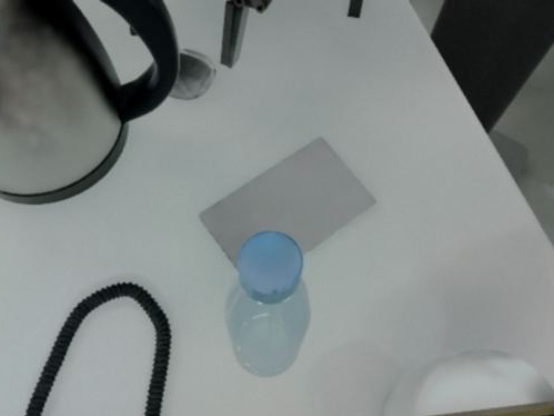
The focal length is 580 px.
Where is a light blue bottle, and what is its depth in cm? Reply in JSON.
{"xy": [278, 326], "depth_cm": 31.5}
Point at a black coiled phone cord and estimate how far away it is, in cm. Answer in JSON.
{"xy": [162, 326], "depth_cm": 47.4}
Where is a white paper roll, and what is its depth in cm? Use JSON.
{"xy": [493, 372], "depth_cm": 37.9}
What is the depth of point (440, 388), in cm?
37.4
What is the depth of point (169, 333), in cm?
47.6
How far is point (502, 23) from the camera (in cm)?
77.9
